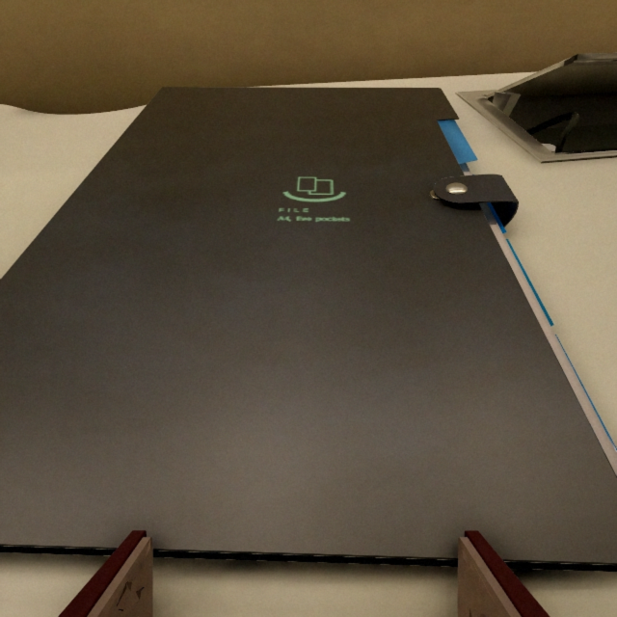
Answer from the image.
Find the real distance, not the image one, between the cable hatch seen at column 534, row 111 and the surface at column 235, row 398. Use a full sentence. Answer: The cable hatch seen at column 534, row 111 and the surface at column 235, row 398 are 16.1 inches apart.
What's the distance from my viewpoint to the cable hatch seen at column 534, row 111? Use a full sentence. Answer: Relative to the camera, the cable hatch seen at column 534, row 111 sits at a depth of 13.9 inches.
Depth reading at the cable grommet lid seen at column 590, row 81? Use a full sentence. Answer: The z-distance from the camera to the cable grommet lid seen at column 590, row 81 is 11.7 inches.
